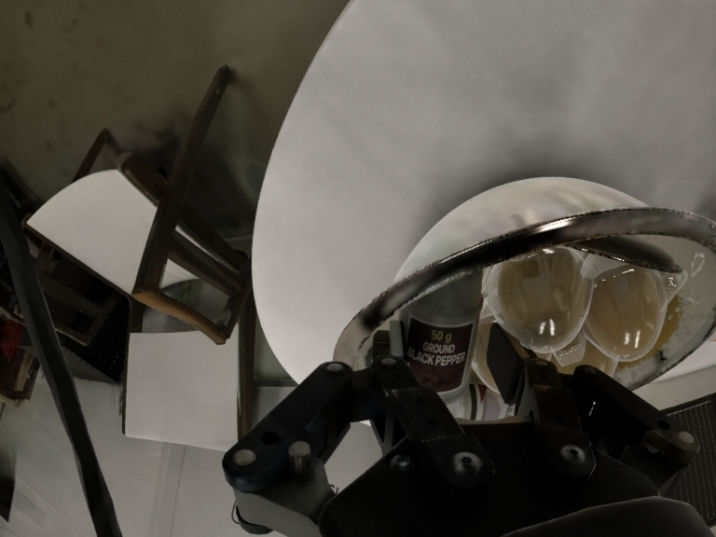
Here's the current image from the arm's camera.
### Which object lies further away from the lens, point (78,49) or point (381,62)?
Between point (78,49) and point (381,62), the one lying at greater depth is point (78,49).

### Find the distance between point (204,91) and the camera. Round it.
In camera coordinates, point (204,91) has a depth of 84 centimetres.

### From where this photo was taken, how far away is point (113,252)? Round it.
In camera coordinates, point (113,252) has a depth of 80 centimetres.

